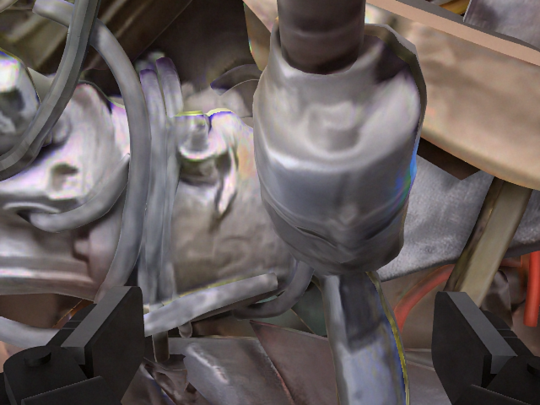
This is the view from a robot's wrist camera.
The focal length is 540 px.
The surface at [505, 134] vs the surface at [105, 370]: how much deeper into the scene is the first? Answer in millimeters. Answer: From the viewpoint, the surface at [505, 134] is farther than the surface at [105, 370] by approximately 96mm.
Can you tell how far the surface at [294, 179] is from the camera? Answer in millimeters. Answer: The estimated depth of the surface at [294, 179] from the camera is 181mm.
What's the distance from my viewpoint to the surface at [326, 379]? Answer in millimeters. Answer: Looking through the camera, the surface at [326, 379] is about 317mm away.
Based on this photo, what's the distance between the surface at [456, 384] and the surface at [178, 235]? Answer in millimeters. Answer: Taking depth into account, the surface at [456, 384] and the surface at [178, 235] are 146mm apart.
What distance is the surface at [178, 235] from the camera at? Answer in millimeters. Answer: The distance between the lens and the surface at [178, 235] is 242mm.
